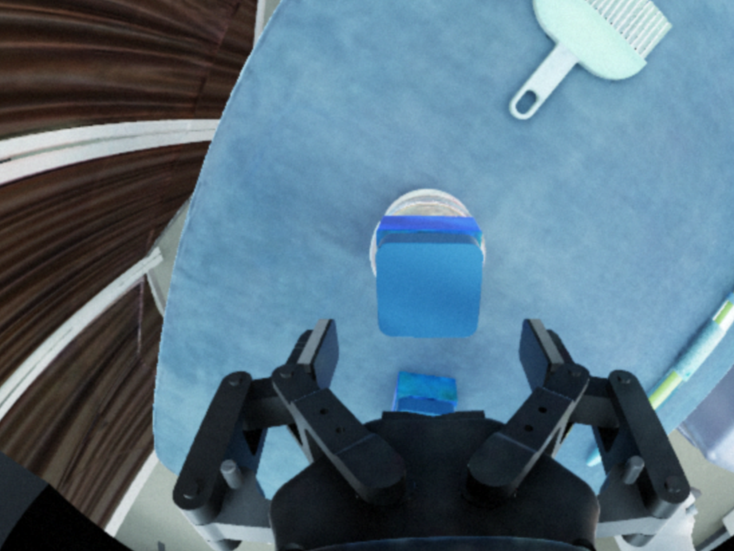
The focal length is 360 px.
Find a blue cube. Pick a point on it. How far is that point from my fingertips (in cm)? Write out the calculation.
Where the fingertips would meet: pixel (429, 330), depth: about 16.9 cm
Blue cube: pixel (411, 250), depth: about 19.2 cm
Ahead = object depth - fingertip depth = 19.2 - 16.9 = 2.3 cm
Right of the fingertips: about -0.9 cm
Down from the fingertips: about -4.0 cm
Total distance = sqrt(ahead^2 + right^2 + down^2) = sqrt(2.3^2 + (-0.9)^2 + (-4.0)^2) = 4.7 cm
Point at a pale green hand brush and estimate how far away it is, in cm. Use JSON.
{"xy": [569, 32], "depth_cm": 22.8}
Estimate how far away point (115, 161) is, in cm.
39.7
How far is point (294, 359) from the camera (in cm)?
13.4
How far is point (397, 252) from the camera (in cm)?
19.3
